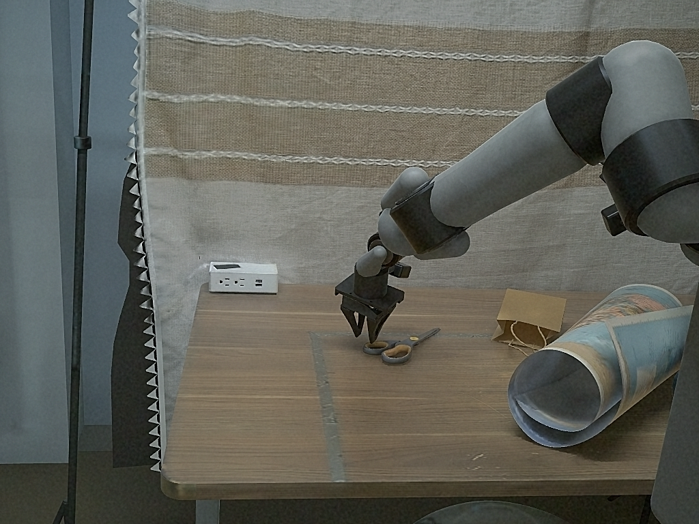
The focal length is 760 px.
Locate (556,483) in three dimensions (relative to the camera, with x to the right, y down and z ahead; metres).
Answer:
(0.266, 0.285, 0.973)

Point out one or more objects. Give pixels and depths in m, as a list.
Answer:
- brown paper bag (523, 318): 1.378 m
- scissors (388, 350): 1.289 m
- white box (261, 279): 1.534 m

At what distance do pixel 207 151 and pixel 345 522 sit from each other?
127.1 cm

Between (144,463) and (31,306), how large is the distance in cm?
79.8

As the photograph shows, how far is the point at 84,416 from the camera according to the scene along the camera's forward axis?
8.708 ft

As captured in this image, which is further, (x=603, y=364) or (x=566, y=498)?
(x=566, y=498)

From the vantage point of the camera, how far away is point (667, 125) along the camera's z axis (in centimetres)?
63.8

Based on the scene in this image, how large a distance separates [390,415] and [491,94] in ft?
2.480

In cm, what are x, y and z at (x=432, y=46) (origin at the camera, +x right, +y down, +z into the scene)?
(16.4, -42.7, 149.8)

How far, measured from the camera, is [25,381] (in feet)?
7.647

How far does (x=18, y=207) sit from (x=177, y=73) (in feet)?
3.221

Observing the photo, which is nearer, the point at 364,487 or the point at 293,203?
the point at 364,487

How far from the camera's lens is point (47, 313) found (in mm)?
2275

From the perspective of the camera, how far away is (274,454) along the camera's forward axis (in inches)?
38.63

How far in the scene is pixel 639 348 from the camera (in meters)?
1.054

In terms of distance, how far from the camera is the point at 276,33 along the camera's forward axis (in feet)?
4.729

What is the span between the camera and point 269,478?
3.044 feet

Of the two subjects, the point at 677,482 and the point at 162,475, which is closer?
the point at 677,482
